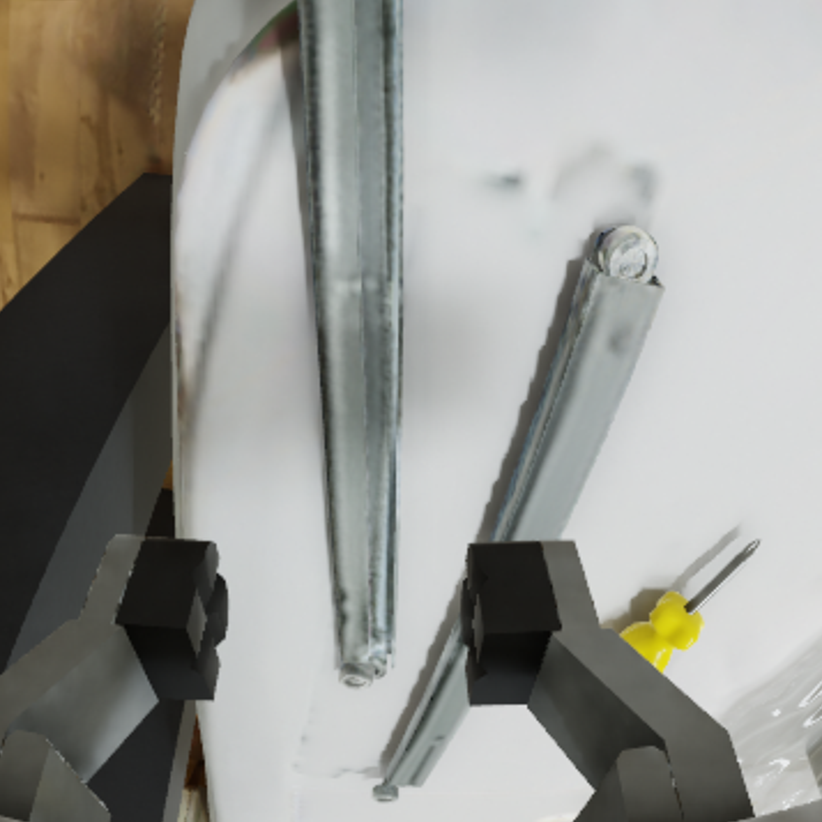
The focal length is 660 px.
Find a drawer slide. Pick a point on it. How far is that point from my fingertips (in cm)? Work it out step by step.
Where the fingertips would meet: pixel (342, 565), depth ≈ 9.3 cm
Drawer slide: pixel (537, 482), depth ≈ 18.0 cm
Forward = object depth − fingertip depth = 18.0 − 9.3 = 8.7 cm
Right of the fingertips ≈ 5.0 cm
Down from the fingertips ≈ -0.1 cm
Total distance = √(forward² + right² + down²) = √(8.7² + 5.0² + (-0.1)²) = 10.0 cm
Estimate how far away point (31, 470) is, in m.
0.332
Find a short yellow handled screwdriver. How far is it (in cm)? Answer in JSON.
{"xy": [685, 627], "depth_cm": 21.1}
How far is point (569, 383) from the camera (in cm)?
16.1
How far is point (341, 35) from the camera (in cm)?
11.8
